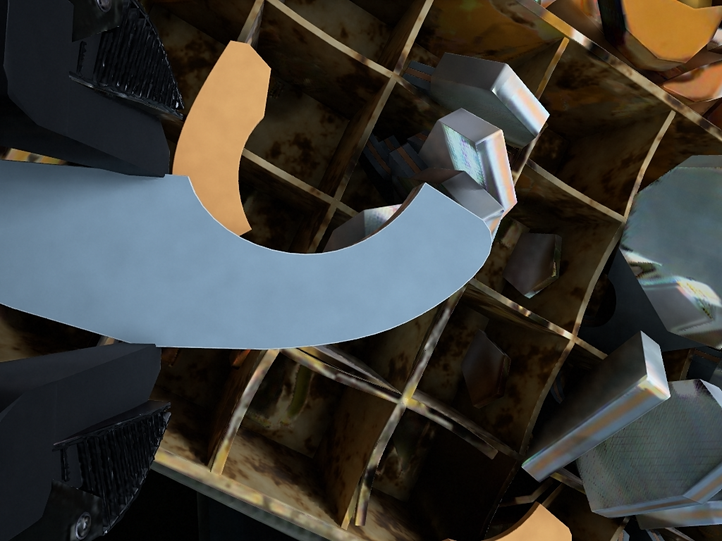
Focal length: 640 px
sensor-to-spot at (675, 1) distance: 400 mm
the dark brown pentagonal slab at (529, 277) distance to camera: 404 mm
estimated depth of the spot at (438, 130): 271 mm
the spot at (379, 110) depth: 318 mm
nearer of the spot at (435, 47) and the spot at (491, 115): the spot at (491, 115)
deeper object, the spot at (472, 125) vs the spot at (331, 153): the spot at (331, 153)
